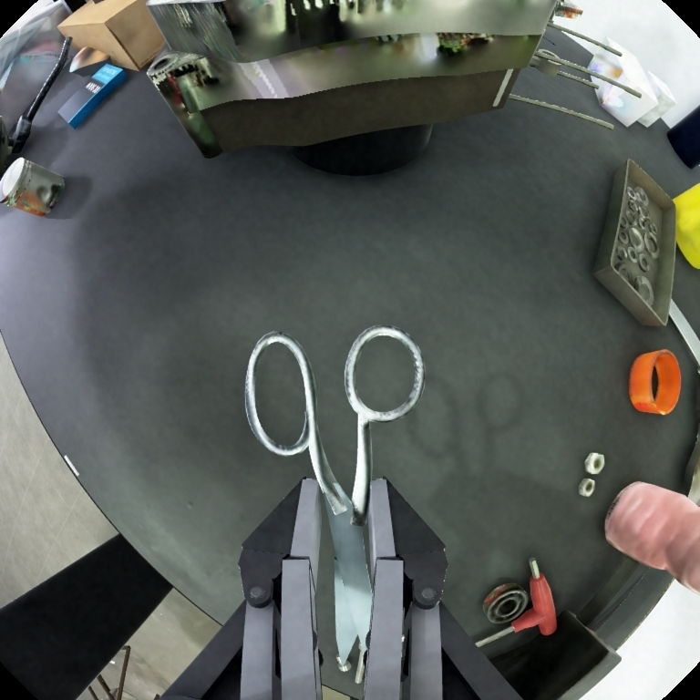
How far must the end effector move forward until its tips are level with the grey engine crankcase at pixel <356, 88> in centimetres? 6.4 centimeters along the approach axis.
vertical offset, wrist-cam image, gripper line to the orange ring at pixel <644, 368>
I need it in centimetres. You need 2.8 centimeters up.
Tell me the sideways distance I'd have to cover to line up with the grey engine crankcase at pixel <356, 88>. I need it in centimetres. Just about 0.5 centimeters right.
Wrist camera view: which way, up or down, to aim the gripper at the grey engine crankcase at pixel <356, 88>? Up.
